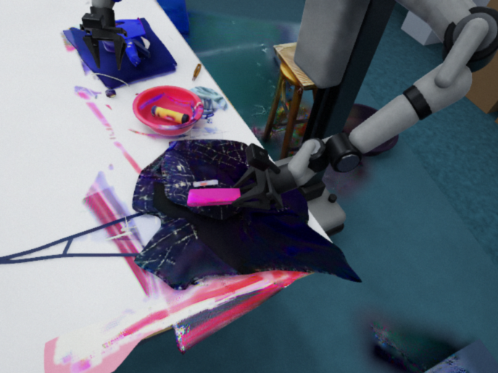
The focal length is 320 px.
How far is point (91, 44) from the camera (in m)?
0.84
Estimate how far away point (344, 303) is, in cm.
149.2
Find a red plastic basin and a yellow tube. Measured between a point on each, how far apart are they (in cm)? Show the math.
Red plastic basin: at (144, 99), depth ≈ 88.2 cm
Yellow tube: at (165, 112), depth ≈ 87.9 cm
Offset across the image ≈ 7.0 cm
Depth offset = 88.2 − 87.9 = 0.3 cm
Distance = √(offset across the image² + depth offset²) = √(7.0² + 0.3²) = 7.0 cm
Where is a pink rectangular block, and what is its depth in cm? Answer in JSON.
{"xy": [226, 198], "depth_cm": 67.8}
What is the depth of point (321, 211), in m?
1.54
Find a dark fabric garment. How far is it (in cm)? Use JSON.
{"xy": [208, 246], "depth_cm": 67.8}
